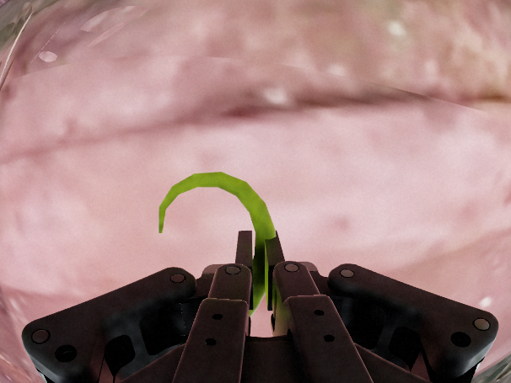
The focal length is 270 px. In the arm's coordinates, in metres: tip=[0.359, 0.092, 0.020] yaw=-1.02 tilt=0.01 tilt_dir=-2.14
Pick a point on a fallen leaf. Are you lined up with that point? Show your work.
Fallen leaf: at (118, 13)
Going straight down, the gripper lands at: (256, 223)
Gap right in the image ≈ -0.090 m
Gap up in the image ≈ 0.136 m
Image right, in the arm's axes = (cos(yaw), sin(yaw)) = (cos(-1.02), sin(-1.02)) = (0.523, -0.852)
Image up, in the arm's axes = (-sin(yaw), cos(yaw)) = (0.852, 0.523)
Move = gap right * image right + gap up * image up = -0.090 * (0.523, -0.852) + 0.136 * (0.852, 0.523) = (0.069, 0.148) m
Target = tip + move = (0.359, 0.092) + (0.069, 0.148) = (0.428, 0.240) m
Length of the move = sqrt(0.069^2 + 0.148^2) = 0.163 m
Lined up (within 0.02 m)? 0.163 >= 0.02, so no
